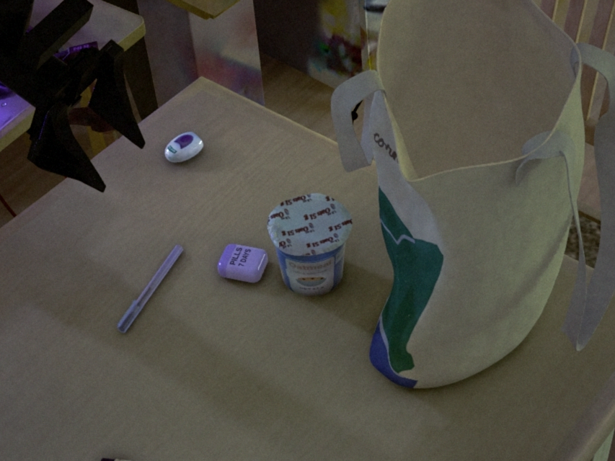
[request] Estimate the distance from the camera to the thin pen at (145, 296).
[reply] around 134 cm
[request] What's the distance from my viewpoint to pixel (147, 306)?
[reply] around 135 cm
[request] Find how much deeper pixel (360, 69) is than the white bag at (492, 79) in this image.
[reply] around 147 cm
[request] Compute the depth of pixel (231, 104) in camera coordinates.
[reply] around 159 cm
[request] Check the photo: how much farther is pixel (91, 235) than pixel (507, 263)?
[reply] around 34 cm
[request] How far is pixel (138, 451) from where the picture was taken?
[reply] around 121 cm
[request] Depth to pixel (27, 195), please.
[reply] around 261 cm
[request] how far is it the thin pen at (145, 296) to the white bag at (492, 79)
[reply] around 47 cm
